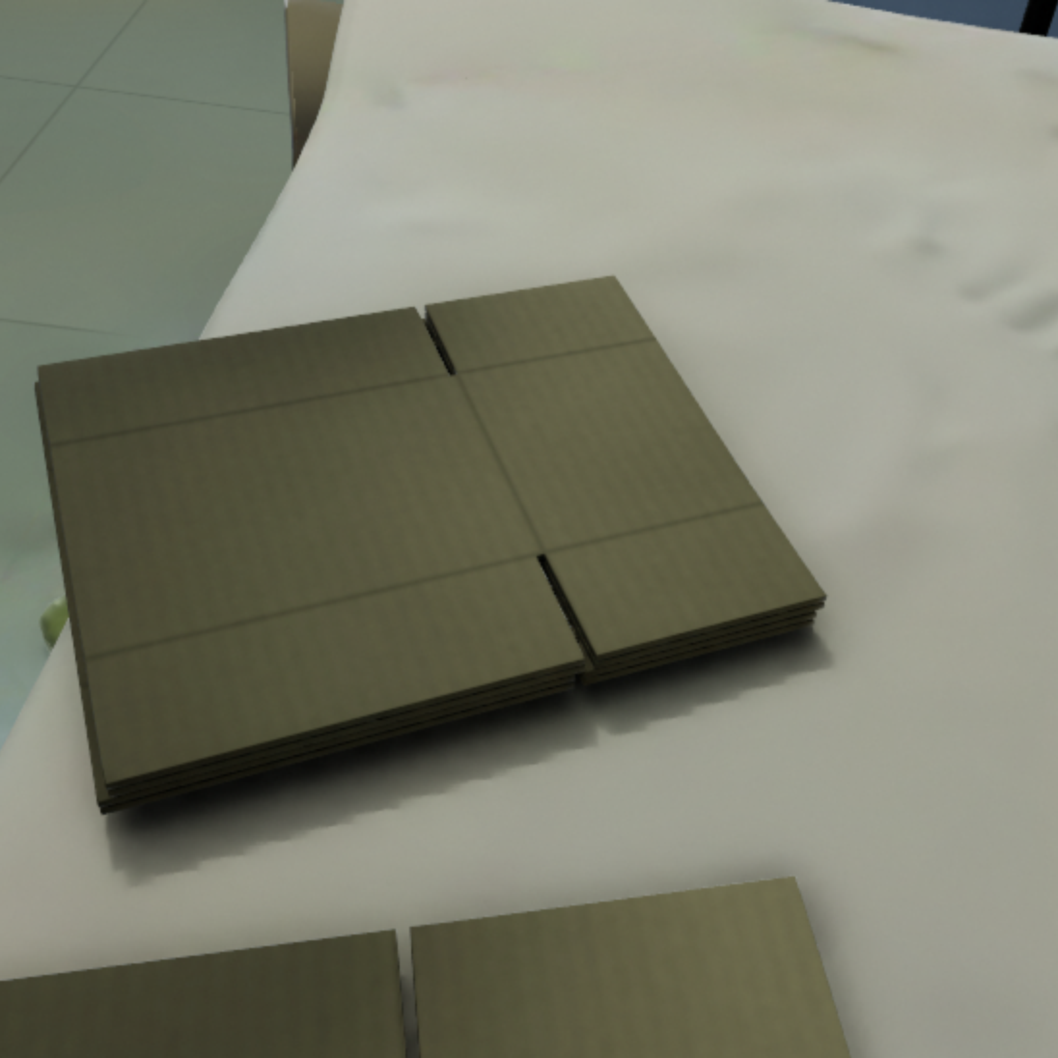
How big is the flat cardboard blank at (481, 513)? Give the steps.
Real size ≈ 20.8 cm
Opposite edges: (71, 582), (741, 470)
Apparent size = √((741 − 71)² + (582 − 470)²) = 679 px
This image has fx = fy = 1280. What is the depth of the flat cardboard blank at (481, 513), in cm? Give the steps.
Depth = focal length × real size / apparent size = 1280 × 20.8 / 679 = 39.2 cm
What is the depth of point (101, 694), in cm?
33.9
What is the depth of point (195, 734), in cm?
33.4
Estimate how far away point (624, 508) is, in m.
0.407
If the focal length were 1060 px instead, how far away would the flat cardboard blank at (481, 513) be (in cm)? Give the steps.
Depth = focal length × real size / apparent size = 1060 × 20.8 / 679 = 32.5 cm
